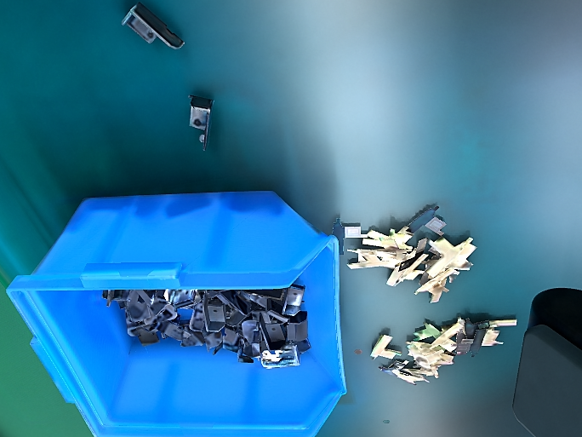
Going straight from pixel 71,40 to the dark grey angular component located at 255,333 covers 17.2 centimetres.
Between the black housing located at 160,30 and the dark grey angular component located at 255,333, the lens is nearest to the black housing.
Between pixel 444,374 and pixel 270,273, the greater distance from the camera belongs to pixel 444,374.
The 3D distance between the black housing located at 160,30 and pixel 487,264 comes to 19.8 centimetres.
